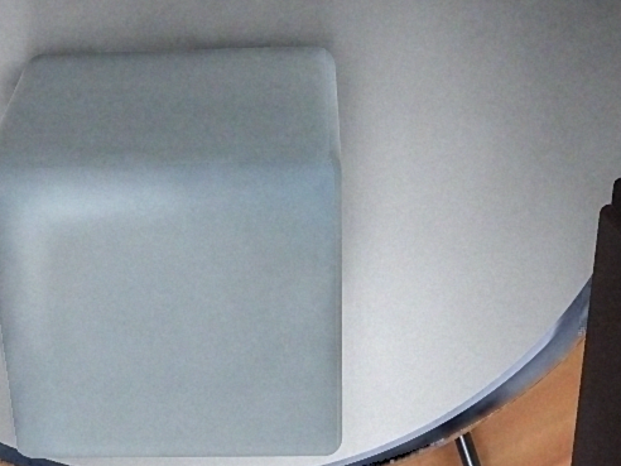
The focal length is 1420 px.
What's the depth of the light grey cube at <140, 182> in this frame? 9.5 cm
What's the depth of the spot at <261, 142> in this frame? 9.7 cm
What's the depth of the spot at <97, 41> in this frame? 11.4 cm
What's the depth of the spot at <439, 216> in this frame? 12.2 cm
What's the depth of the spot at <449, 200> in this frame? 12.1 cm
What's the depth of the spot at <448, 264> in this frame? 12.4 cm
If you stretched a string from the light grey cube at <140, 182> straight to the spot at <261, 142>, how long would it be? 0.9 cm
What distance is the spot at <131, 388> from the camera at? 10.2 cm
